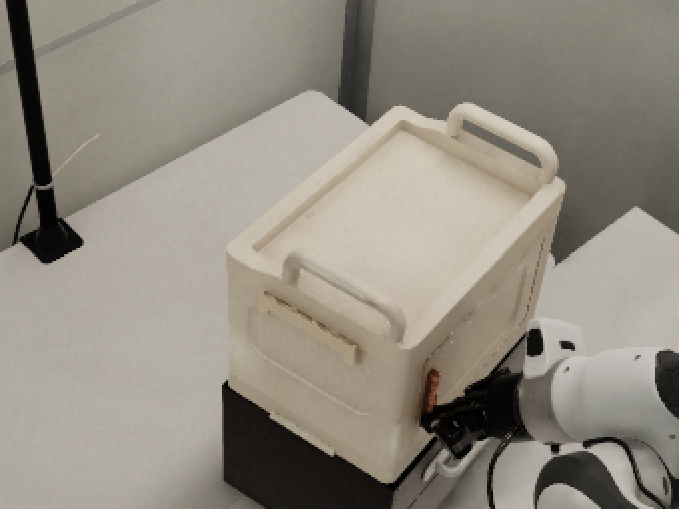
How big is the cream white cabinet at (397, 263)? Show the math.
Real span ~ 45.2 cm
Opposite edges: (268, 411), (518, 128)
Apparent span = sqrt((518 - 268)**2 + (411 - 128)**2) = 378 px
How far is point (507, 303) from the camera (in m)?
1.563
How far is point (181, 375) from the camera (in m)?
1.849
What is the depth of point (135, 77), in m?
2.014
